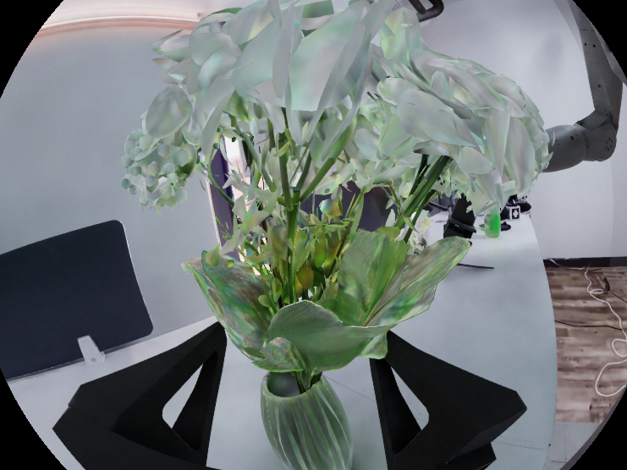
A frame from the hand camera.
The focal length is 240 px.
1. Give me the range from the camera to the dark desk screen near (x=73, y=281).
10.9 inches
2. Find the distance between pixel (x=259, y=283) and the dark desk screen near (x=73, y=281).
18.1 inches
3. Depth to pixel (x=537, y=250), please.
17.8 inches
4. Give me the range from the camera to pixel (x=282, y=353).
3.5 inches
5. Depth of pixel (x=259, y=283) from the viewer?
4.6 inches
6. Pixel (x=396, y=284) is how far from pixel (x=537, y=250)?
27.0 inches
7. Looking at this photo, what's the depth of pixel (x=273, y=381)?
5.0 inches
